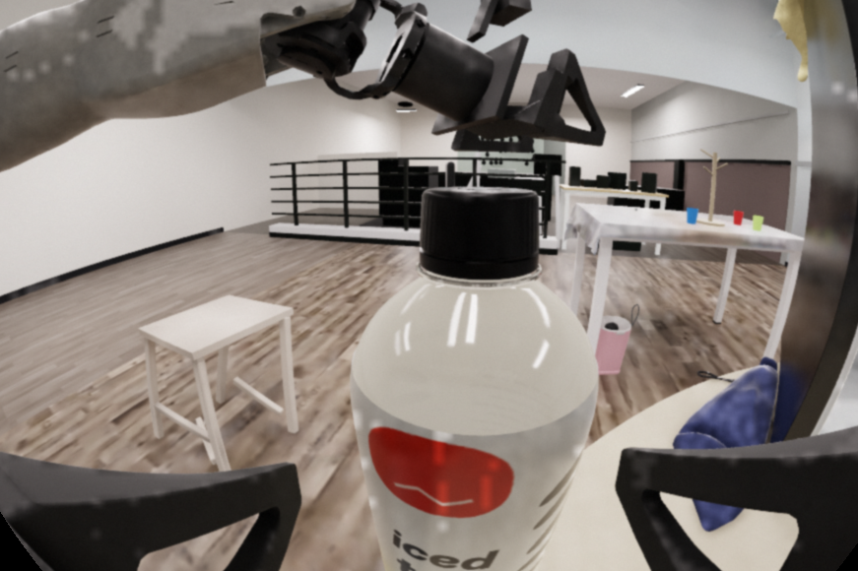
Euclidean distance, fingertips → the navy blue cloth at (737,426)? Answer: About 0.305 m
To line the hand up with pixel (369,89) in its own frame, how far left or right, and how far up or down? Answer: Left by 0.052 m, up by 0.177 m
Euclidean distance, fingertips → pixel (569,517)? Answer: About 0.194 m
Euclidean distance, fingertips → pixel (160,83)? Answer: About 0.220 m
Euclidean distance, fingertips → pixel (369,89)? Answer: About 0.224 m
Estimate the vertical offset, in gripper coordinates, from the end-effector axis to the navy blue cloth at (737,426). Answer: Down by 0.088 m
